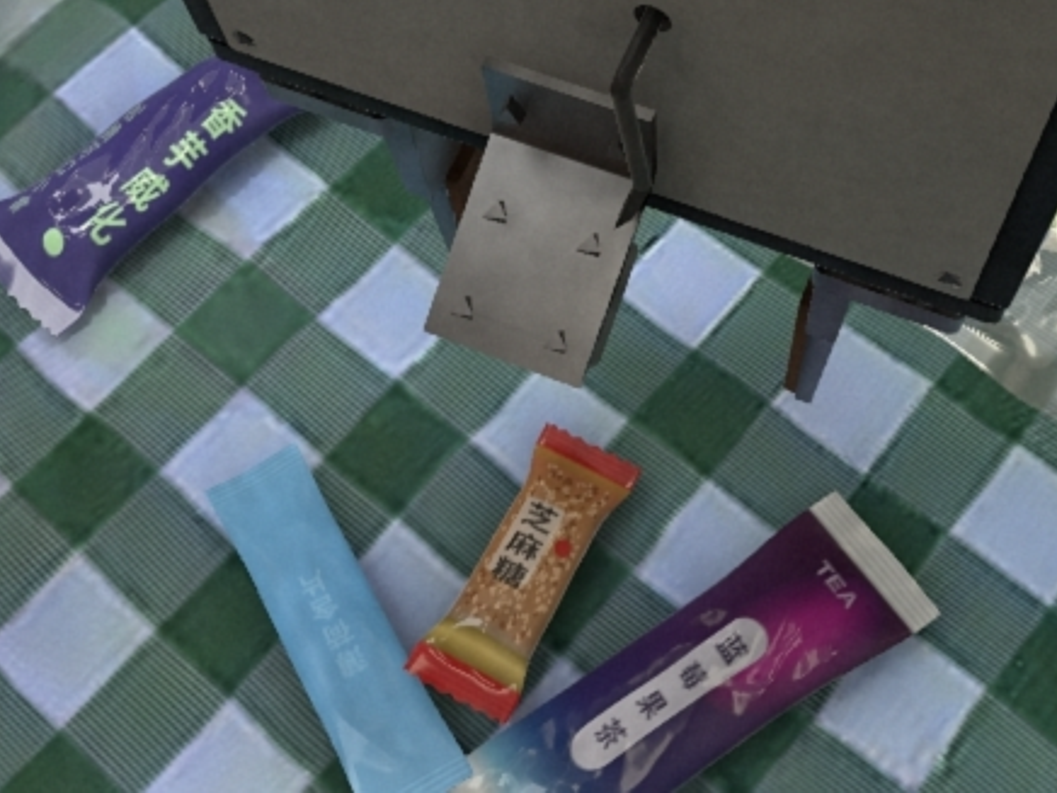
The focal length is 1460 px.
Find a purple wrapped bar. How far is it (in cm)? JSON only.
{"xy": [88, 212], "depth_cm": 39.1}
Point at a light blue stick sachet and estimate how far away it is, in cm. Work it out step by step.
Position in the image: (306, 592)
Edge pixels: (291, 660), (382, 610)
Apparent size = sqrt((382 - 291)^2 + (660 - 610)^2) = 104 px
Physical size ≈ 2.4 cm
Depth = focal length * physical size / apparent size = 1460 * 2.4 / 104 = 33.7 cm
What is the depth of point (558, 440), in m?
0.370
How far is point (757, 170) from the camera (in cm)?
21.4
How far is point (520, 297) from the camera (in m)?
0.228
